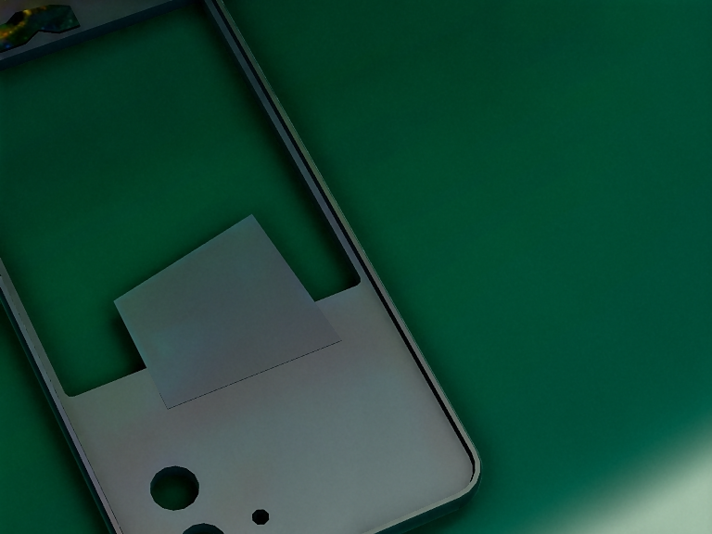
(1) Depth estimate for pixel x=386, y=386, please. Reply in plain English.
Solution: I'd say 19.0 inches.
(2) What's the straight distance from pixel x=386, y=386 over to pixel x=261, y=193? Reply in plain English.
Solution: About 2.3 inches.
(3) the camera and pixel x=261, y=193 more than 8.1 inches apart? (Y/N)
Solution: Y
